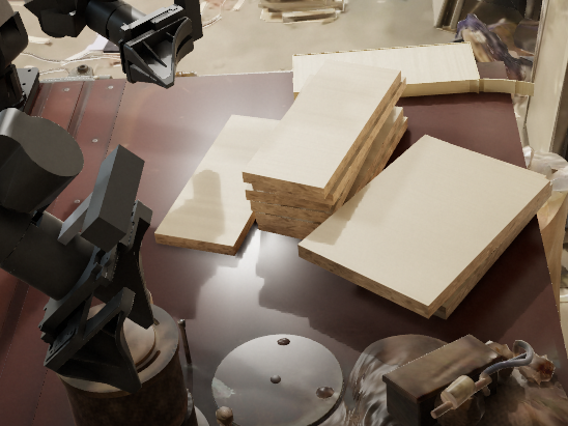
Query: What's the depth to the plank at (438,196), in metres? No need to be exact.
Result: ~1.3m
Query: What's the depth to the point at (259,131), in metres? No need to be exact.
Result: ~1.5m
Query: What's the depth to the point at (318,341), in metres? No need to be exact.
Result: ~1.2m
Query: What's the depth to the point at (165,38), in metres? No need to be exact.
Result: ~1.4m
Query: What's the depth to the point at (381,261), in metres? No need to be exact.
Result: ~1.2m
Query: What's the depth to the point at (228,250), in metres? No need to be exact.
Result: ~1.4m
